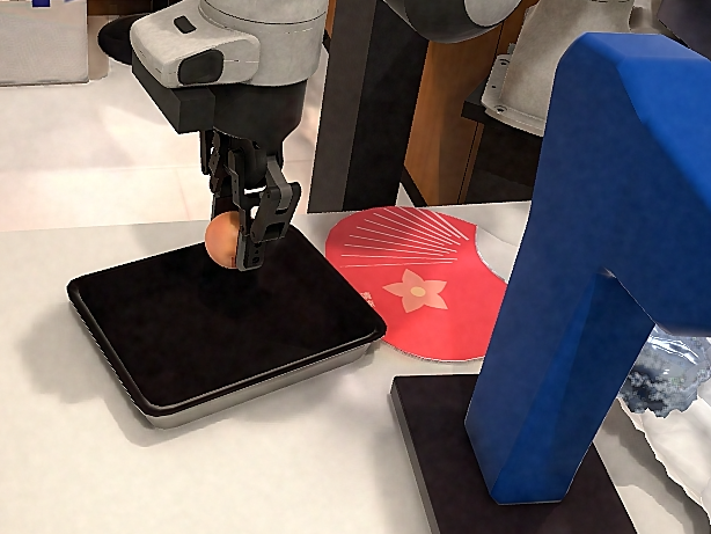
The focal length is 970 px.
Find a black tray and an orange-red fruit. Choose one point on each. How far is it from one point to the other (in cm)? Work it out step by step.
Black tray: pixel (240, 343), depth ~ 86.0 cm
Orange-red fruit: pixel (228, 225), depth ~ 77.3 cm
Offset in the image plane ~ 10.2 cm
Depth offset = 86.0 - 77.3 = 8.7 cm
Distance = sqrt(offset in the image plane**2 + depth offset**2) = sqrt(10.2**2 + 8.7**2) = 13.4 cm
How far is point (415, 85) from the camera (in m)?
1.98
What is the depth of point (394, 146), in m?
2.05
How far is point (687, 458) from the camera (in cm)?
74.4
